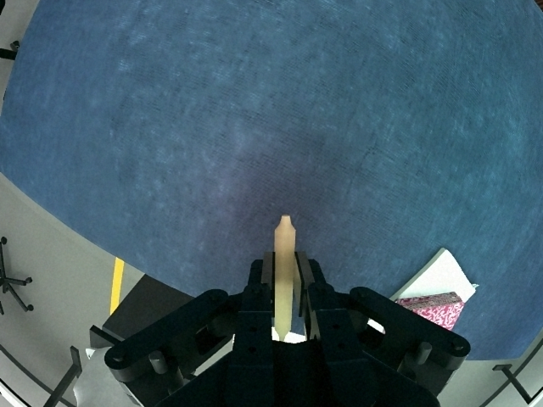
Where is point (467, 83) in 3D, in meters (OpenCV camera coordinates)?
(0.195, -0.119, 0.164)

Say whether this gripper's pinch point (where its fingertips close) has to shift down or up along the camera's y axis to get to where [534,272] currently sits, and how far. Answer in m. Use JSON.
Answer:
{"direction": "down", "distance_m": 0.080}

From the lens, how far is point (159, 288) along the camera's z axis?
14.54 inches

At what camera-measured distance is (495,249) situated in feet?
0.695

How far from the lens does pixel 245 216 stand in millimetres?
198

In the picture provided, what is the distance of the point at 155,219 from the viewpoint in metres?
0.199

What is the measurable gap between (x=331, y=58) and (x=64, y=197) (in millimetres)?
292

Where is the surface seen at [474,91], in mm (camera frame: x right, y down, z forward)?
(205, -114, 166)

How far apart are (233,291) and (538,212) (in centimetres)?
43.3

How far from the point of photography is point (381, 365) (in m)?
0.059

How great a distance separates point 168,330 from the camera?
0.074m

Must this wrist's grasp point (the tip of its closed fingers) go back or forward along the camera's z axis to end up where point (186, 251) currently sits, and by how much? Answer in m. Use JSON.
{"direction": "forward", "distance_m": 0.066}

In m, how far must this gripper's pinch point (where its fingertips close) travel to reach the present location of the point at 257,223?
0.066

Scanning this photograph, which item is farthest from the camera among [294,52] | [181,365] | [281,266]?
[294,52]

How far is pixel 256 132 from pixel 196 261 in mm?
125

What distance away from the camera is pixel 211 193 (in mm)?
193

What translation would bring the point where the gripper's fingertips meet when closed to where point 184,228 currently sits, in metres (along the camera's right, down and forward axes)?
(-0.083, -0.018, 0.060)

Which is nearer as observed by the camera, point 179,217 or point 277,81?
point 277,81

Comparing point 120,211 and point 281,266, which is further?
point 120,211

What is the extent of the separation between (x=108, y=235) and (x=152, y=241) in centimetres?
5.3

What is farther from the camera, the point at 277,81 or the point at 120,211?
the point at 120,211

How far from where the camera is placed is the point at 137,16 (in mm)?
150

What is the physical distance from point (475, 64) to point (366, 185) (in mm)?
186

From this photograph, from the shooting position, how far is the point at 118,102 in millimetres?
171

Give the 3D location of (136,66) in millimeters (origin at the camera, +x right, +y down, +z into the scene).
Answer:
(-117, -118, 164)

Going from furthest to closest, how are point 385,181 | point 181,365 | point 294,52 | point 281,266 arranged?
point 385,181 > point 294,52 > point 281,266 > point 181,365

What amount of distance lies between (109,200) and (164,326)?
171 mm
